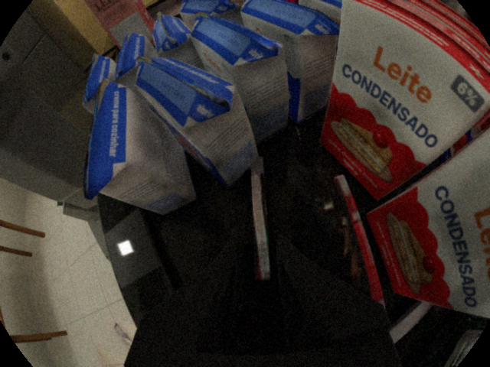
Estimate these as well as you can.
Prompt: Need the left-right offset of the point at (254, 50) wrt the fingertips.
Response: left 0.3 centimeters

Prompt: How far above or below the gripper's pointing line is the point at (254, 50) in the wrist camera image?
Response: up 10.5 centimeters

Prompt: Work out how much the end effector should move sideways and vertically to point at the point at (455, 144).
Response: right 16.9 centimeters and up 7.2 centimeters

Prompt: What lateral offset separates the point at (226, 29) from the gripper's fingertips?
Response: left 1.8 centimeters

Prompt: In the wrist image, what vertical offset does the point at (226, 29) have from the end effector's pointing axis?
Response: up 12.3 centimeters

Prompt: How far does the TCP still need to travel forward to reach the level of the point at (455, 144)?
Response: roughly 1.2 centimeters

